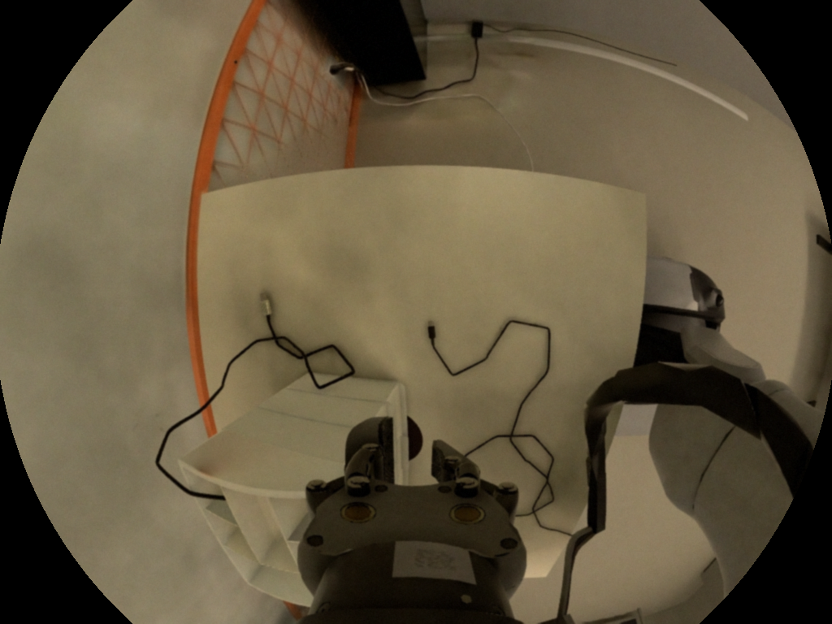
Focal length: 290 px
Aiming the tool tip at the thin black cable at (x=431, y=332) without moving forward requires 2.2 centimeters right and 7.2 centimeters up.
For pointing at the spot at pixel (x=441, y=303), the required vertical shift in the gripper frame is up.
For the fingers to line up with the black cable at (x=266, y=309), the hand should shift 23.8 centimeters left.
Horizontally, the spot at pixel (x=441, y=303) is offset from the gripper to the right.
